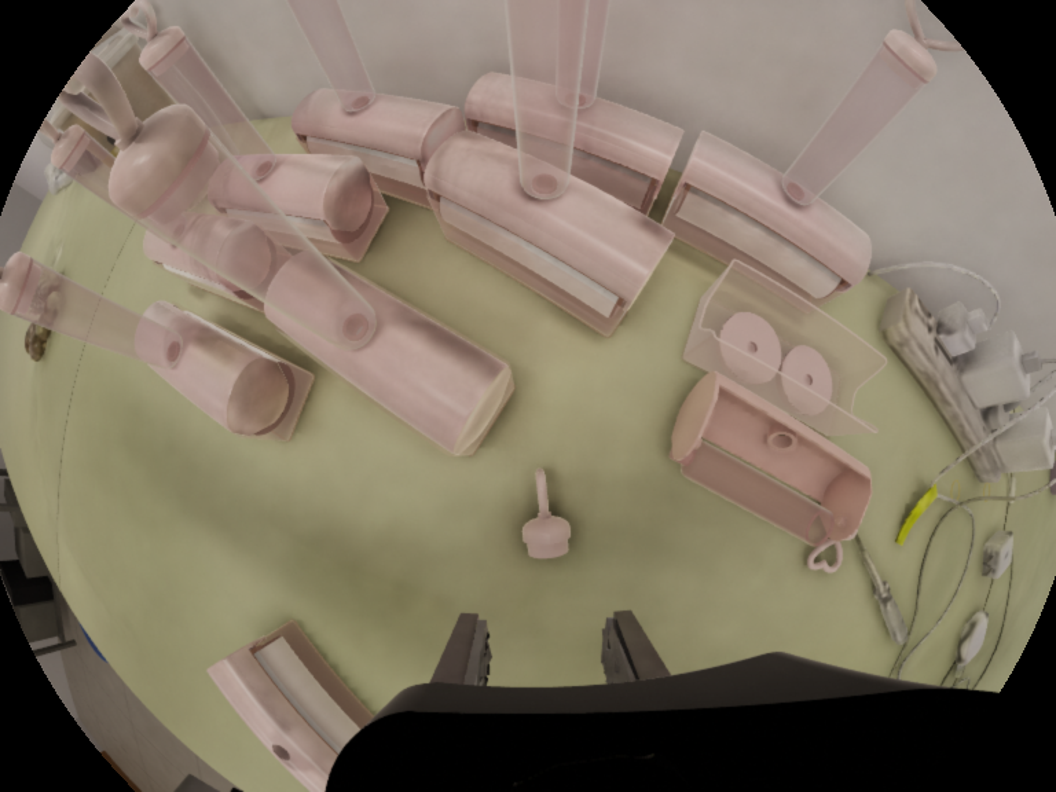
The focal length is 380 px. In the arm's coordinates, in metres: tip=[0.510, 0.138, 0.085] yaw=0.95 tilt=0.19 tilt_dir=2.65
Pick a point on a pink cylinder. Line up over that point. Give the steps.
Pink cylinder: pixel (789, 244)
Spot straight below the gripper: (542, 551)
Gap right in the picture ≈ 0.133 m
Gap up in the picture ≈ 0.151 m
Picture right, in the arm's axes = (cos(yaw), sin(yaw)) = (cos(0.95), sin(0.95)) = (0.582, 0.813)
Picture up, in the arm's axes = (-sin(yaw), cos(yaw)) = (-0.813, 0.582)
Move = gap right × picture right + gap up × picture up = 0.133 × (0.582, 0.813) + 0.151 × (-0.813, 0.582) = (-0.045, 0.196) m
New position = tip + move = (0.510, 0.138) + (-0.045, 0.196) = (0.465, 0.334) m
Length of the move = √((-0.045)² + 0.196²) = 0.201 m
Lined up before the move (within 0.02 m)? 0.201 ≥ 0.02, so no
